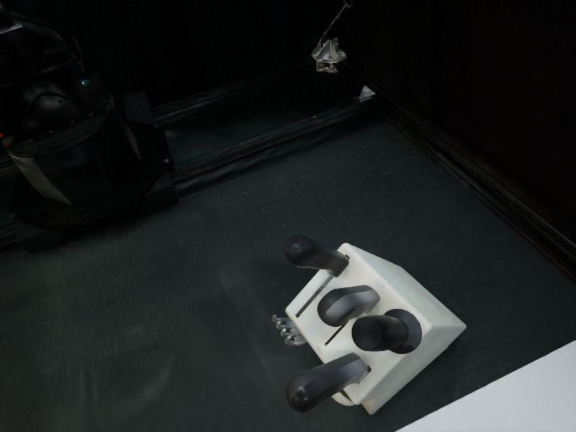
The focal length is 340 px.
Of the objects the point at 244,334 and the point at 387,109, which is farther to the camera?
the point at 387,109

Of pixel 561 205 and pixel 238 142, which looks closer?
pixel 561 205

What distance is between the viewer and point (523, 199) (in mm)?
376

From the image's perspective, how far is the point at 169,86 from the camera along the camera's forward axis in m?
0.579

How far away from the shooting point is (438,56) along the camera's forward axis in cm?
40.4

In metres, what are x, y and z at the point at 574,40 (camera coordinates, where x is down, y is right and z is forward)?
(-0.139, 0.227, 0.268)

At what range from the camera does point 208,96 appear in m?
0.583

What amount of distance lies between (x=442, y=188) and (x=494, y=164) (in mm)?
61

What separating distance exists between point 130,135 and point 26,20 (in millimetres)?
158

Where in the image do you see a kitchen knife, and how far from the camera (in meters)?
(348, 309), 0.154 meters

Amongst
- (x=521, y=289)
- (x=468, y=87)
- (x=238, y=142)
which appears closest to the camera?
(x=521, y=289)

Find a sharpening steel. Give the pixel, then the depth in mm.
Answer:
(397,329), 156 mm

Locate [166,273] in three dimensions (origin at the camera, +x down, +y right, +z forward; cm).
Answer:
(6.5, -13.7, 38.3)

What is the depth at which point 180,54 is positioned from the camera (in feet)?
1.775

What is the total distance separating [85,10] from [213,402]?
0.533 metres

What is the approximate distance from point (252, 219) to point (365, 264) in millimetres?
233

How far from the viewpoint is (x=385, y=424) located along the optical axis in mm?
270

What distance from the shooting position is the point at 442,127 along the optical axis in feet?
1.464

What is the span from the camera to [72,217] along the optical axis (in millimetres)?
397
